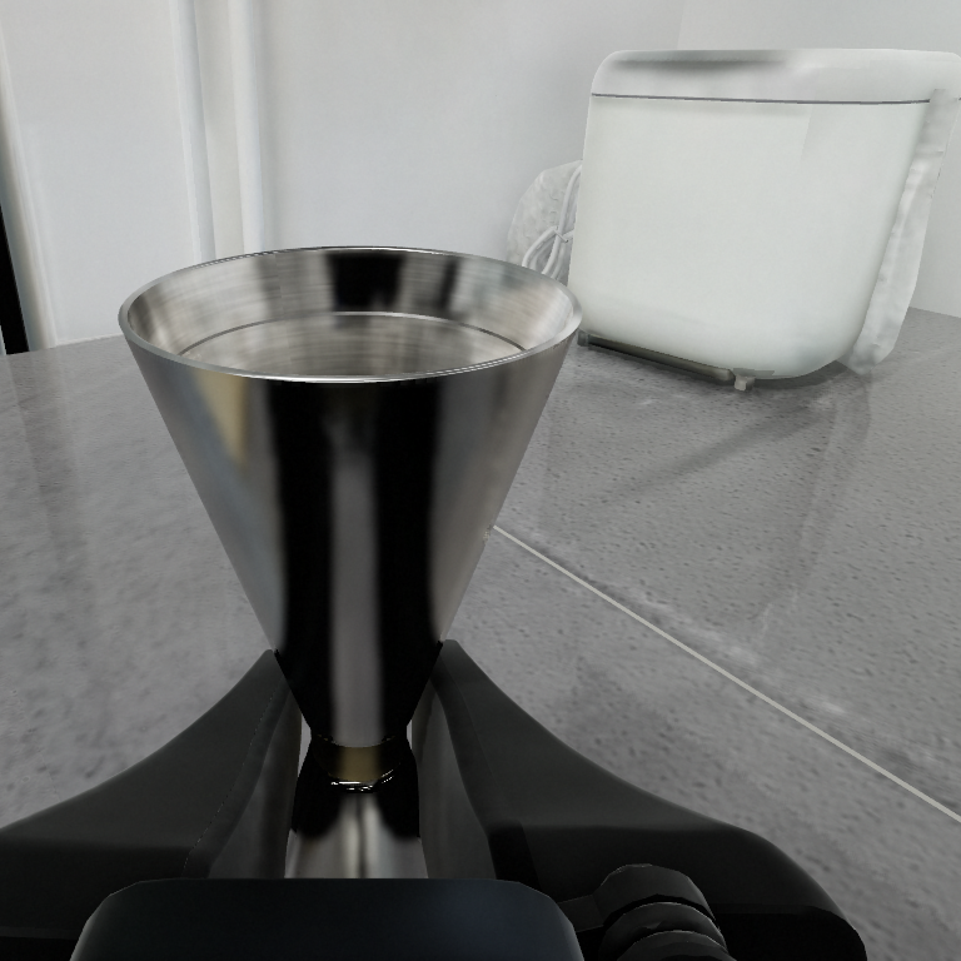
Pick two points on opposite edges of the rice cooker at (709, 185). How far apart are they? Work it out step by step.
Physical span ≈ 21.5 cm
Edge pixels: (583, 153), (924, 241)
Span in the image = sqrt((924 - 583)^2 + (241 - 153)^2) = 352 px
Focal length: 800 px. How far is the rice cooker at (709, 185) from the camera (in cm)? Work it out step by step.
Depth = focal length * physical span / span in the image = 800 * 21.5 / 352 = 48.9 cm
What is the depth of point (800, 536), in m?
0.355
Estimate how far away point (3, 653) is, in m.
0.281
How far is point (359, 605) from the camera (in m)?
0.083
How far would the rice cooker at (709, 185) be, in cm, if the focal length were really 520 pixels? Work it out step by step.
Depth = focal length * physical span / span in the image = 520 * 21.5 / 352 = 31.8 cm
